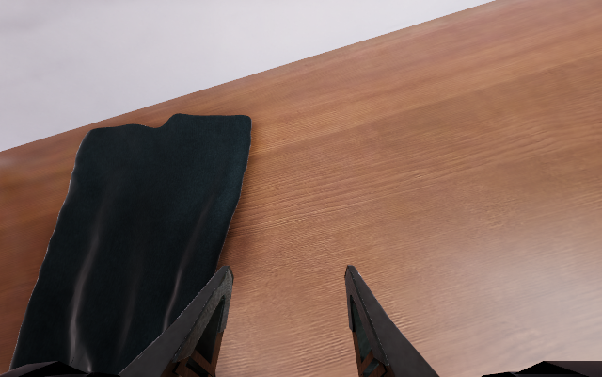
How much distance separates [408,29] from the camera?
11.45 inches

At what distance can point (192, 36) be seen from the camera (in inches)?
9.25

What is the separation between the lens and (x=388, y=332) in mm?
67

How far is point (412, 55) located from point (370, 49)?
0.06 meters

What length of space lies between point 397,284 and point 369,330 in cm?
14.4

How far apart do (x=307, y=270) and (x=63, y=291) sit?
282 mm

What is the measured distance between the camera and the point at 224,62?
0.27m

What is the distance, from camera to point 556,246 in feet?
0.59

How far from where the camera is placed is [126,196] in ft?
0.78

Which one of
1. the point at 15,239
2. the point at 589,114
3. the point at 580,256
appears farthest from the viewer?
the point at 15,239

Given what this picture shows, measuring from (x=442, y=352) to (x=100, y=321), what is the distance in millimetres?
336

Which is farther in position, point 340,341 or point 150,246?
point 150,246

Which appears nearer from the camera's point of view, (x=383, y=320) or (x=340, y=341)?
(x=383, y=320)

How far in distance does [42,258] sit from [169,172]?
20.2 cm

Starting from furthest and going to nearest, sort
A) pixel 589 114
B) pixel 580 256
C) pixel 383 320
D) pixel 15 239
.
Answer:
1. pixel 15 239
2. pixel 589 114
3. pixel 580 256
4. pixel 383 320

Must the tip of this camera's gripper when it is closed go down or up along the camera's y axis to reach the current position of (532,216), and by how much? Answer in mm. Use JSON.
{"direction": "up", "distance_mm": 20}

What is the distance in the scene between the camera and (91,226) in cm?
23.3

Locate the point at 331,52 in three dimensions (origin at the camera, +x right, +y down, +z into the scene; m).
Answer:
(0.049, -0.217, 0.295)

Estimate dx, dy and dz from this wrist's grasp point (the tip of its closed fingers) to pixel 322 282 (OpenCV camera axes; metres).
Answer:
(0.029, 0.050, 0.087)

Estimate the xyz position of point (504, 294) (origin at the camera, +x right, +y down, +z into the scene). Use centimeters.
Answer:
(19.1, 9.9, 17.3)

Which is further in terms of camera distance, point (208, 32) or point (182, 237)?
point (208, 32)

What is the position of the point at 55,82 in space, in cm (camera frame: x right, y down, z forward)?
(-32.4, -14.0, 24.4)

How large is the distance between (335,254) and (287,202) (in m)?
0.08

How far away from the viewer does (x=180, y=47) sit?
0.24 m

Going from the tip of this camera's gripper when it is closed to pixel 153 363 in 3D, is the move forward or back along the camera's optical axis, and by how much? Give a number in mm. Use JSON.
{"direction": "back", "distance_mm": 50}

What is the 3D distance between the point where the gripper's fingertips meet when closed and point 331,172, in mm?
149

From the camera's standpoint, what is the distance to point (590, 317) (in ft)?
0.53
